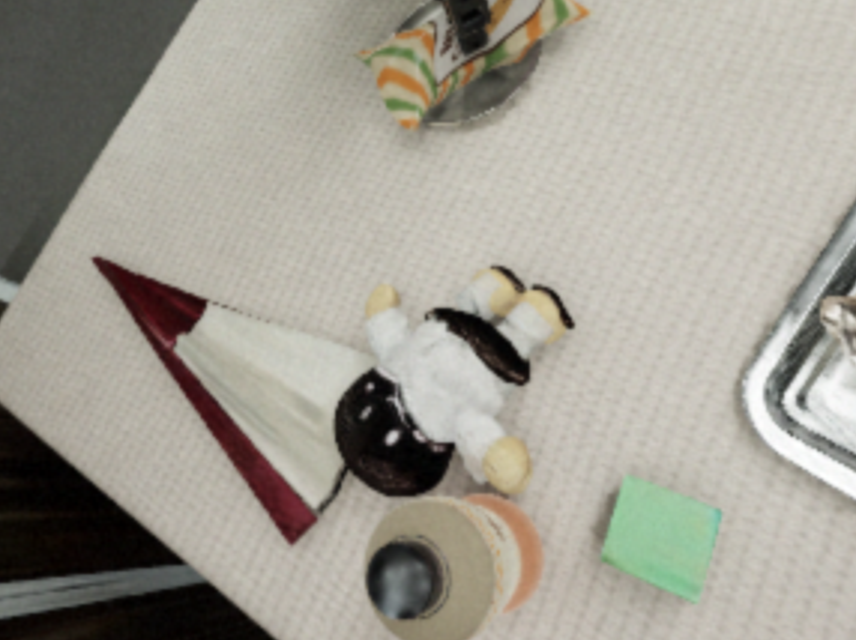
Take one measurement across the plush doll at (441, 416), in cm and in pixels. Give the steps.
Actual size ≈ 15.6 cm
Opposite edges: (419, 496), (482, 269)
Size in the image = √((482 − 419)² + (496 − 269)²) = 236 px
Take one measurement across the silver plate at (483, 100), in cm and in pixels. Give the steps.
Actual size ≈ 9.5 cm
Opposite edges: (434, 125), (538, 61)
Size in the image = √((538 − 434)² + (125 − 61)²) = 122 px
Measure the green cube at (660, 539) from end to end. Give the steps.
Actual size ≈ 4.8 cm
Opposite edges: (646, 579), (679, 493)
Size in the image = √((679 − 646)² + (579 − 493)²) = 92 px
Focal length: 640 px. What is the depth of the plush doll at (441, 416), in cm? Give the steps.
Distance from the camera = focal length × actual size ÷ size in the image = 640 × 15.6 ÷ 236 = 42.3 cm
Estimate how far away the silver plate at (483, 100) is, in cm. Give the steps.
Distance from the camera = focal length × actual size ÷ size in the image = 640 × 9.5 ÷ 122 = 49.8 cm
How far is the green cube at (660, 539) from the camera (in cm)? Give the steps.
Distance from the camera = focal length × actual size ÷ size in the image = 640 × 4.8 ÷ 92 = 33.4 cm
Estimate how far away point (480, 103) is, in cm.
53.7
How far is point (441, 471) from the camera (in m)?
0.413
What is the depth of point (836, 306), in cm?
35.7
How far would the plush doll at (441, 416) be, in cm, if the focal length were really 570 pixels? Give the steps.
Distance from the camera = focal length × actual size ÷ size in the image = 570 × 15.6 ÷ 236 = 37.7 cm
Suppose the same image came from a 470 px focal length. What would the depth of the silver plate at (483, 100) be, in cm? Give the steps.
Distance from the camera = focal length × actual size ÷ size in the image = 470 × 9.5 ÷ 122 = 36.6 cm
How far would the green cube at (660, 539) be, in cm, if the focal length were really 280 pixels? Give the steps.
Distance from the camera = focal length × actual size ÷ size in the image = 280 × 4.8 ÷ 92 = 14.6 cm
